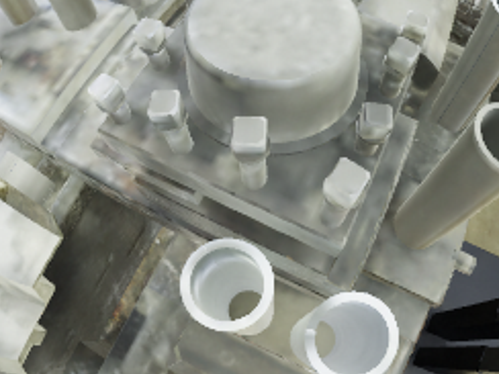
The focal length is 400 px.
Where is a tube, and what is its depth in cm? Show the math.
Location: (225, 254)
Edge pixels: (180, 287), (274, 287)
Size in pixels = 274 - 180 = 94 px
Physical size ≈ 4.4 cm
Depth = focal length · physical size / size in pixels = 400 · 4.4 / 94 = 18.7 cm
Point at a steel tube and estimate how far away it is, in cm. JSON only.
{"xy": [497, 129], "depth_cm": 21.1}
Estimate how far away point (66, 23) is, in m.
0.395
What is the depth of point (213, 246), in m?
0.188
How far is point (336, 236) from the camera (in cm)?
18.2
